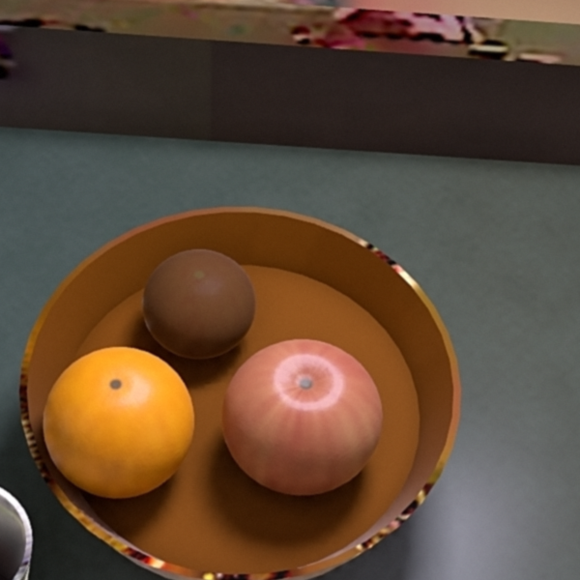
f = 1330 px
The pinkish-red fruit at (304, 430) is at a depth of 25.9 inches.
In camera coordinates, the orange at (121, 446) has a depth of 25.7 inches.
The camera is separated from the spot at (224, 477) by 28.2 inches.
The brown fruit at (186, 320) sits 28.4 inches from the camera.
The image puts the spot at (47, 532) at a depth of 30.1 inches.
